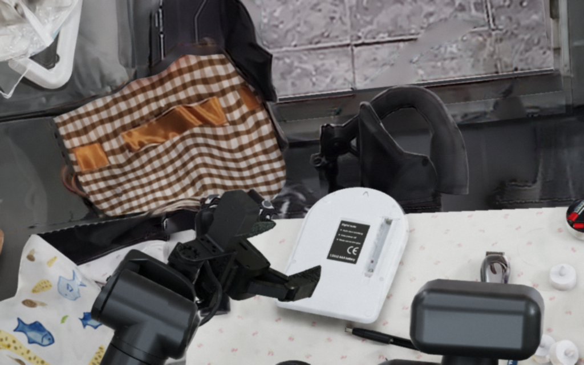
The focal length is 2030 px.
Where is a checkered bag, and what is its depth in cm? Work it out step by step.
Position in the image: (172, 145)
Edges: (74, 171), (267, 116)
Span in the image = √((267 − 74)² + (171 − 116)²) = 201 px
Real span ≈ 37.8 cm
Depth = focal length × real span / span in the image = 2030 × 37.8 / 201 = 381.8 cm
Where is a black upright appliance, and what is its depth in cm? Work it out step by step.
Position in the image: (355, 145)
Edges: (318, 153), (465, 146)
Span in the image = √((465 − 318)² + (153 − 146)²) = 147 px
Real span ≈ 26.6 cm
Depth = focal length × real span / span in the image = 2030 × 26.6 / 147 = 367.3 cm
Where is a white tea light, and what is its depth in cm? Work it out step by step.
Position in the image: (568, 355)
Edges: (549, 352), (578, 352)
Span in the image = 578 − 549 = 29 px
Real span ≈ 4.1 cm
Depth = focal length × real span / span in the image = 2030 × 4.1 / 29 = 287.0 cm
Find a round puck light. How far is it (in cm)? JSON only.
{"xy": [572, 207], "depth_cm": 292.9}
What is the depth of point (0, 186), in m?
3.775
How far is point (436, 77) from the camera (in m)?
4.518
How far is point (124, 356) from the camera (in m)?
2.540
